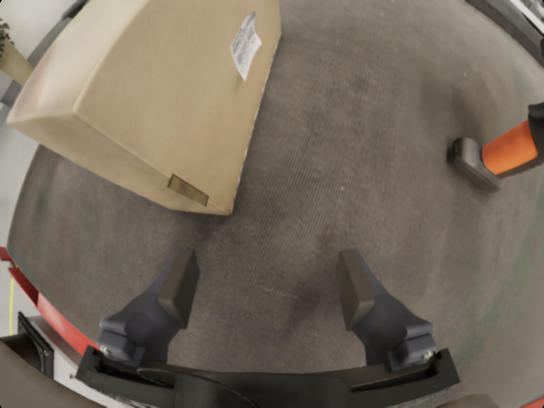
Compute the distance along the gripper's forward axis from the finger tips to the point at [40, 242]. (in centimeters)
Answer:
3.0 cm along the approach axis.
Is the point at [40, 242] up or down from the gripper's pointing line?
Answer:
To aim directly at the point at [40, 242], the end effector must shift, in its own frame, down.
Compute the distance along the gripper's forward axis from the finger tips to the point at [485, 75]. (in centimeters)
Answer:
20.6 cm along the approach axis.
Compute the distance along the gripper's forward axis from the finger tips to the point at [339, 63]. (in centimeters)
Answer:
16.8 cm along the approach axis.
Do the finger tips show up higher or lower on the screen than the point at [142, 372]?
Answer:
In the picture, the finger tips appear higher than the point at [142, 372].
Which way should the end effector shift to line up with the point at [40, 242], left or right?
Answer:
Left for the point at [40, 242].
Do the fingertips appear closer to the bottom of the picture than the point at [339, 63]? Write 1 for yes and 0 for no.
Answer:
1.
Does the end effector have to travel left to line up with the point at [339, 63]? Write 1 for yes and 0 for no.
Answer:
0
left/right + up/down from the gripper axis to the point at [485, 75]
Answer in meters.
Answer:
Shift 0.358 m to the right and 0.166 m up.
